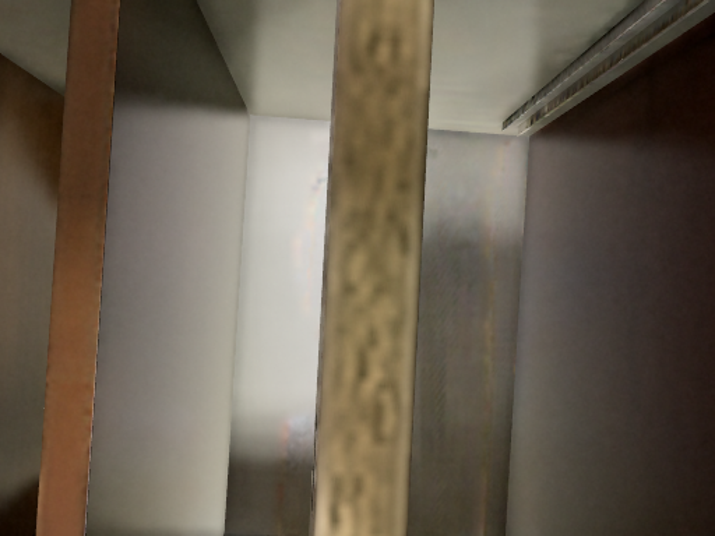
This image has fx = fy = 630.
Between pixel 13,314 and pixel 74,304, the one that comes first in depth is pixel 74,304.
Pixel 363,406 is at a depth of 11 cm.
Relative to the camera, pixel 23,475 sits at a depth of 47 cm.
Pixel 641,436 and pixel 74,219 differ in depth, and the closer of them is pixel 74,219.
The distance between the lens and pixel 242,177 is 50 cm.
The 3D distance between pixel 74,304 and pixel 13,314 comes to 29 cm.
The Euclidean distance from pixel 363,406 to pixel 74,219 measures 13 cm.
